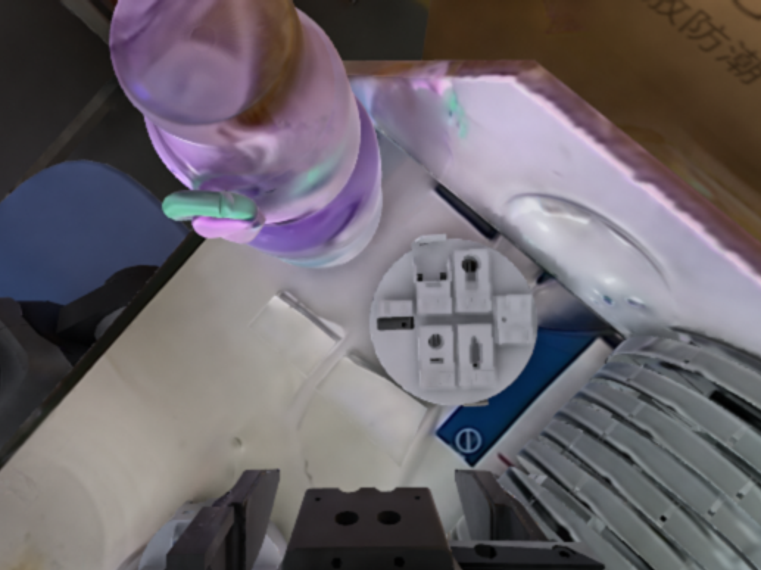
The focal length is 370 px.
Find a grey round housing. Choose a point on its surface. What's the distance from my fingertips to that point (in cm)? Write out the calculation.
Where the fingertips would meet: pixel (367, 474), depth ≈ 18.0 cm
Grey round housing: pixel (486, 310), depth ≈ 22.8 cm
Ahead = object depth - fingertip depth = 22.8 - 18.0 = 4.8 cm
Right of the fingertips ≈ 7.3 cm
Down from the fingertips ≈ -7.7 cm
Total distance = √(ahead² + right² + down²) = √(4.8² + 7.3² + (-7.7)²) = 11.6 cm
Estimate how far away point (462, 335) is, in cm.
22.9
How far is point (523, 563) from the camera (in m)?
0.091
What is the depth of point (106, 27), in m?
0.829
